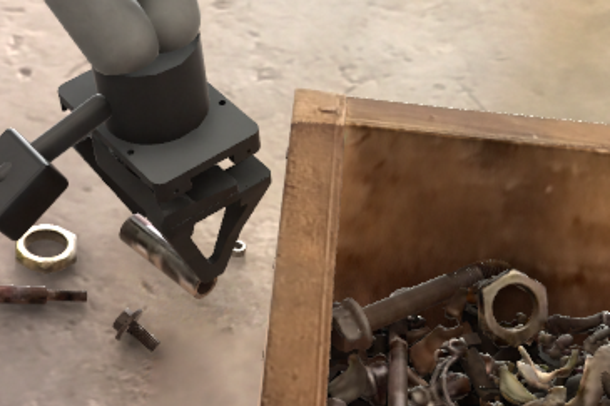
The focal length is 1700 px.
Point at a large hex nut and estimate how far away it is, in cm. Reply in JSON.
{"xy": [515, 340], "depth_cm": 80.2}
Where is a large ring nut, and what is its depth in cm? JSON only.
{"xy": [71, 248], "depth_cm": 98.4}
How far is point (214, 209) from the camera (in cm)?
87.0
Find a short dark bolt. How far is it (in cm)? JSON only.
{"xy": [144, 336], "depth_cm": 93.1}
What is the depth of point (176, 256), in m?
0.943
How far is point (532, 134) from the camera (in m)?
0.775
